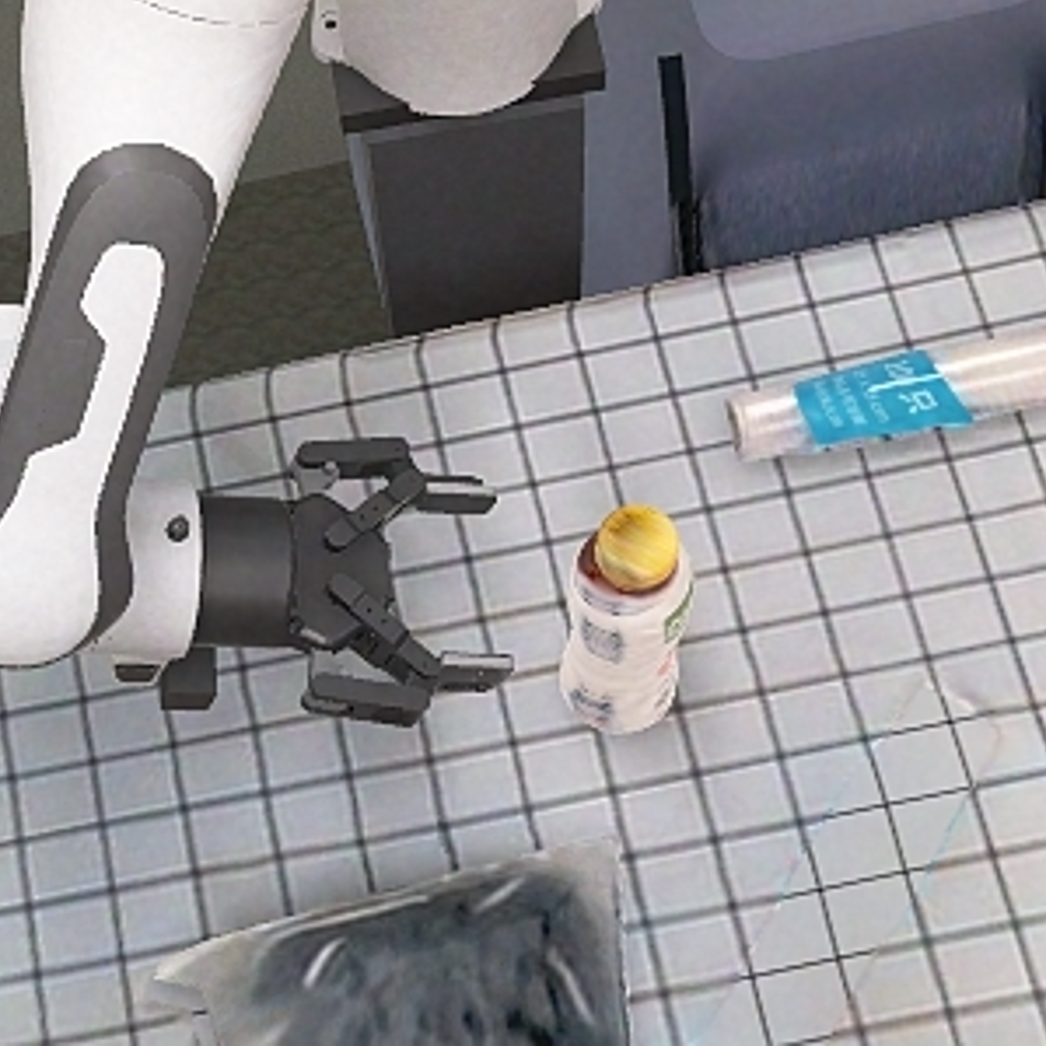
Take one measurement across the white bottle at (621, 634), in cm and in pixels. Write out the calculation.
Physical size ≈ 5.3 cm
Opposite edges: (574, 629), (678, 642)
Size in the image = √((678 − 574)² + (642 − 629)²) = 105 px
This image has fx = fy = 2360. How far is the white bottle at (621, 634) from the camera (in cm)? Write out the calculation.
Distance from the camera = focal length × physical size / size in the image = 2360 × 5.3 / 105 = 119.1 cm
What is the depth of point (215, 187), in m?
0.917
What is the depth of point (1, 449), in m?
0.951
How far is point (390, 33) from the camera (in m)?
1.457
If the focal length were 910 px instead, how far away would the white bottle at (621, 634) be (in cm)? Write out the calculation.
Distance from the camera = focal length × physical size / size in the image = 910 × 5.3 / 105 = 45.9 cm
